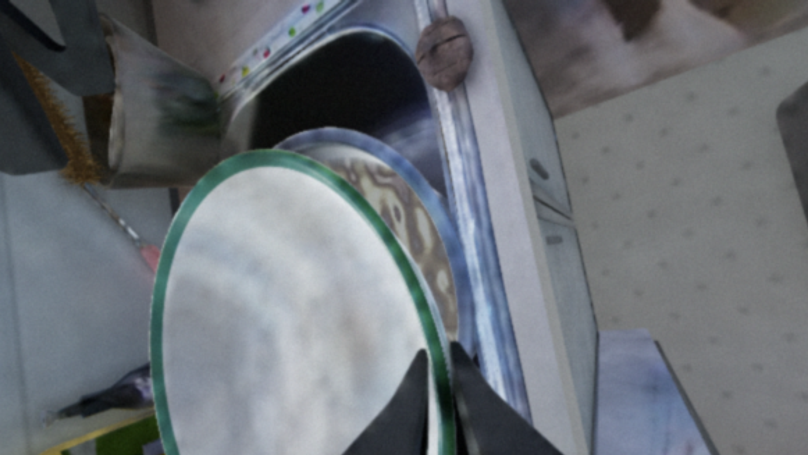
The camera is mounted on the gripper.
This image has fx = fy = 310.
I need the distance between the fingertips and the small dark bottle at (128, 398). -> approx. 41.8 centimetres
